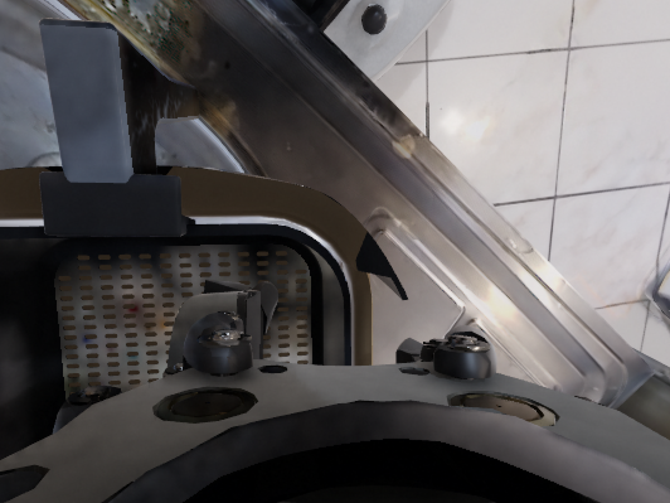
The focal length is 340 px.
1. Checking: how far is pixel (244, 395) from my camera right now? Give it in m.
The distance from the camera to pixel (244, 395) is 0.048 metres.
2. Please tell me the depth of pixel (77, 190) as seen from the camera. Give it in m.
From the viewpoint of this photo, pixel (77, 190) is 0.137 metres away.
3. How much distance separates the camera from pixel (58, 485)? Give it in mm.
The distance from the camera to pixel (58, 485) is 26 millimetres.
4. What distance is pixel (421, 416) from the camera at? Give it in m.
The range from the camera to pixel (421, 416) is 0.018 metres.
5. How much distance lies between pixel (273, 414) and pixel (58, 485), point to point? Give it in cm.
Measured point to point, pixel (273, 414) and pixel (58, 485) are 2.1 centimetres apart.
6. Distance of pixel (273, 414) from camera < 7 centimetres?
Yep.
